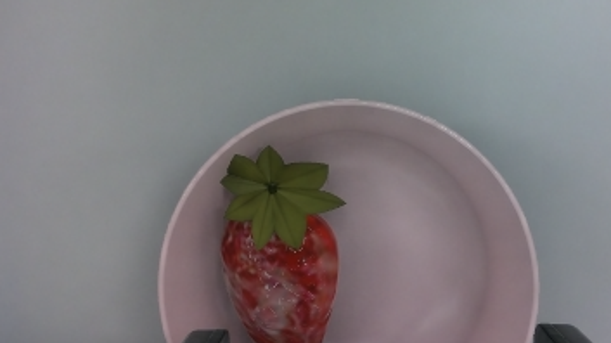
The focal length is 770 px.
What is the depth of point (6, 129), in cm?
28.5
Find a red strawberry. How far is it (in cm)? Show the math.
Pixel: (289, 314)
Opposite edges: (219, 252), (339, 252)
Span in pixels = 339 - 219 = 120 px
True span ≈ 4.1 cm
Distance = focal length × true span / span in pixels = 770 × 4.1 / 120 = 26.3 cm
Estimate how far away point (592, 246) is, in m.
0.28
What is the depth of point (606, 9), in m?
0.28
